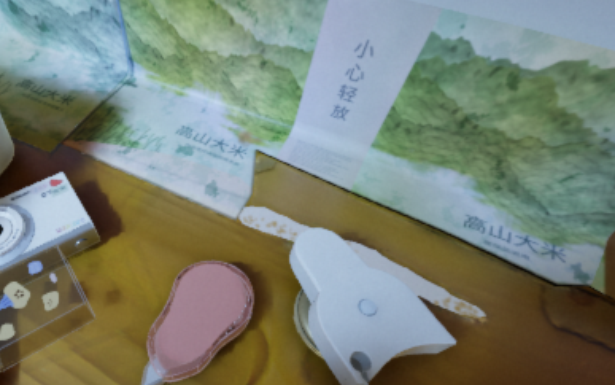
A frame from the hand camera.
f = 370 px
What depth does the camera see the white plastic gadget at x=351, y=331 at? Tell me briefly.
Looking through the camera, the white plastic gadget at x=351, y=331 is about 0.191 metres away.
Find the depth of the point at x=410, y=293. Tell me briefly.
The range from the camera to the point at x=410, y=293 is 0.213 metres.
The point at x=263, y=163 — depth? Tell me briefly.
The distance from the camera to the point at x=263, y=163 is 0.300 metres.
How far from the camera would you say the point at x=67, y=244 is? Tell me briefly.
In this image, the depth of the point at x=67, y=244 is roughly 0.198 metres.
